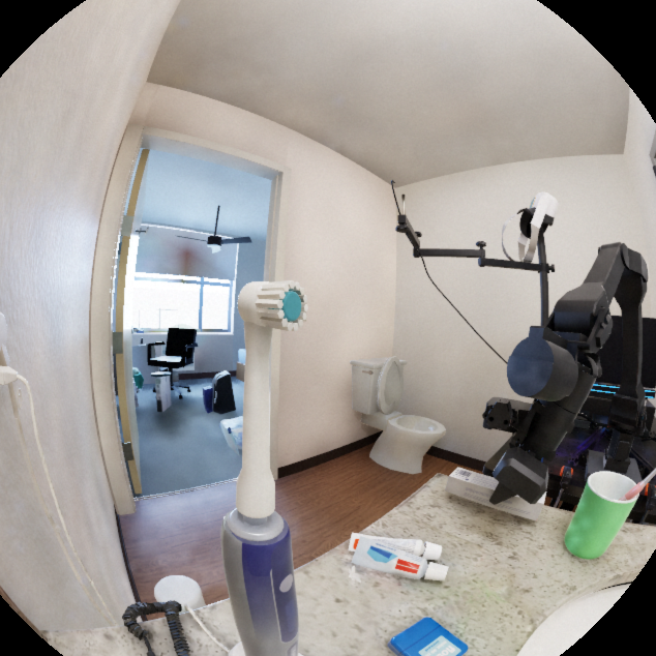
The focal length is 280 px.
Query: The blue floss container @ (430,628) vs the squeezed tube @ (382,558): is the first one farther from the camera?
A. No
B. Yes
Result: A.
Query: Could you check which is nearer to the camera, the spot at pixel (478,426) or the electric toothbrush @ (266,587)?
A. the electric toothbrush @ (266,587)
B. the spot at pixel (478,426)
Result: A.
Query: Checking: how far is the spot at pixel (499,318) from my camera right now?
A. 4594 mm
B. 1795 mm
C. 2872 mm
D. 7350 mm
Result: B.
Query: What's the z-distance of the green mug @ (594,476) from the camera?
A. 347 mm
B. 190 mm
C. 633 mm
Result: B.
